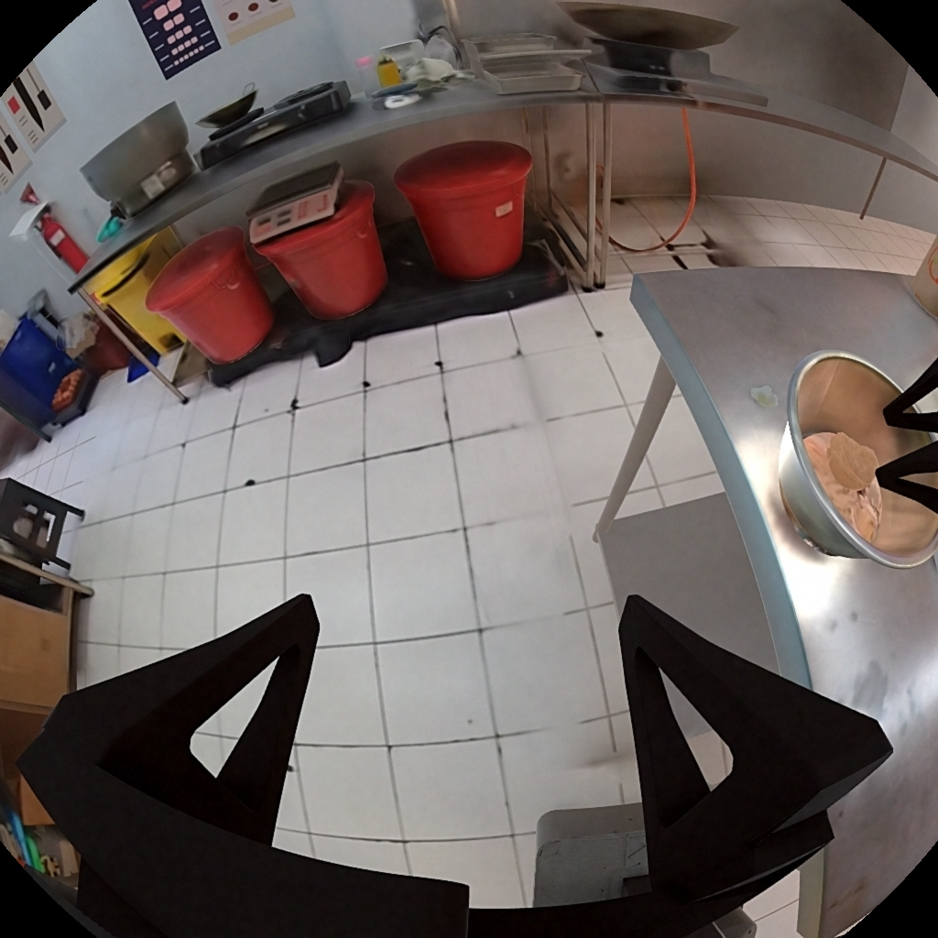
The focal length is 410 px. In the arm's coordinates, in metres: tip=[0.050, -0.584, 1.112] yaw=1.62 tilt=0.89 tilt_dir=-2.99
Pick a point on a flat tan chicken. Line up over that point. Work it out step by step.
Flat tan chicken: pixel (856, 467)
Going straight down, the gripper lands at: (525, 655)
Error right in the image ≈ 0.274 m
Error up in the image ≈ 0.095 m
Image right, in the arm's axes = (cos(yaw), sin(yaw)) = (cos(1.62), sin(1.62)) = (-0.049, 0.999)
Image up, in the arm's axes = (-sin(yaw), cos(yaw)) = (-0.999, -0.049)
Move = error right · image right + error up · image up = 0.274 · (-0.049, 0.999) + 0.095 · (-0.999, -0.049) = (-0.108, 0.269) m
Goal = tip + move = (0.050, -0.584) + (-0.108, 0.269) = (-0.058, -0.315) m
Distance to move = √((-0.108)² + 0.269²) = 0.290 m
Lined up before the move (within 0.02 m)? 0.290 ≥ 0.02, so no
